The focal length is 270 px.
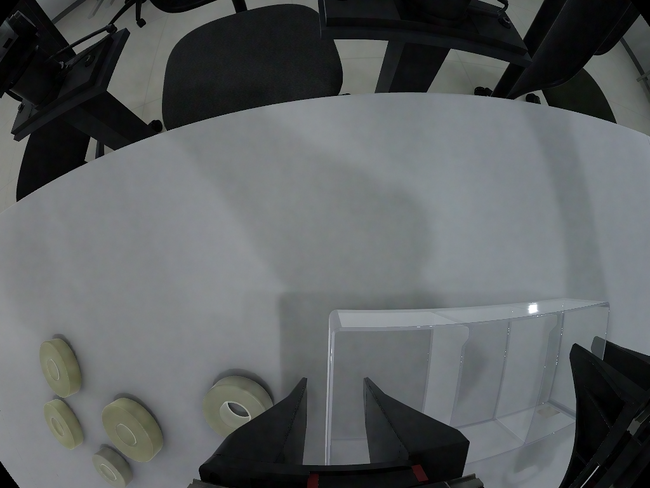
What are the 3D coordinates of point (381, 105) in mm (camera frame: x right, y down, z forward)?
(43, -105, 183)

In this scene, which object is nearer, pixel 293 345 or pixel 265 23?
pixel 293 345

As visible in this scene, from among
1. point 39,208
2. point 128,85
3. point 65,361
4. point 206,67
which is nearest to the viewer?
point 65,361

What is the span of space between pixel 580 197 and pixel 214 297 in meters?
0.336

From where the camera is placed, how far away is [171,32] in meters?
1.053

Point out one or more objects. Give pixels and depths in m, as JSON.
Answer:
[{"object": "small pale ring", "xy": [115, 460], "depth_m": 0.144}, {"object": "yellow disc", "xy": [126, 416], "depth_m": 0.143}]

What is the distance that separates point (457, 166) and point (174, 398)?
0.918 ft

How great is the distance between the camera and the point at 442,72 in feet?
3.305

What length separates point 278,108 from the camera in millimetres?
183

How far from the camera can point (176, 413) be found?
16.2 centimetres

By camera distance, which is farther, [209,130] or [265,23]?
[265,23]

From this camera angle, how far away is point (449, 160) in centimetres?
17.9

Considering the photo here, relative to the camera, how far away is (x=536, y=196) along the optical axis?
17.7 cm

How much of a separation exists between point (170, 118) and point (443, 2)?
602 mm

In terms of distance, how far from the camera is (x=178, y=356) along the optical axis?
167mm

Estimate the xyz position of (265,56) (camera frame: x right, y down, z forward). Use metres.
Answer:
(-0.142, -0.447, 0.526)

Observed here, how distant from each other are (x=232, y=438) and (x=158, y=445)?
172mm

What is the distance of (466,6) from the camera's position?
0.484 ft
